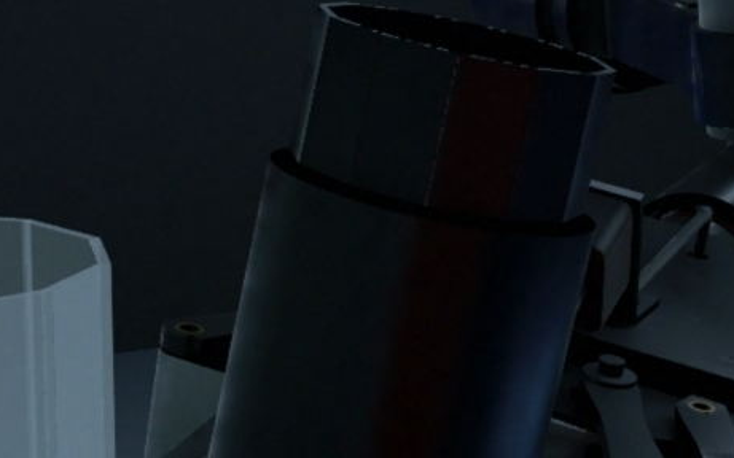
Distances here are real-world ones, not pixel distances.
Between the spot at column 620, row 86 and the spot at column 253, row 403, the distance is 0.483 m.
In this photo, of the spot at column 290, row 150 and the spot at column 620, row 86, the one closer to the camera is the spot at column 290, row 150.
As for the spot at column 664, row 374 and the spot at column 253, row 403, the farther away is the spot at column 664, row 374.
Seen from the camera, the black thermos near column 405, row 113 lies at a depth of 0.394 m.
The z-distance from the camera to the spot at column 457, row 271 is 0.394 m.
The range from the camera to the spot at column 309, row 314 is 0.401 m.
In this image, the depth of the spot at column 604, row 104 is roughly 0.412 m.
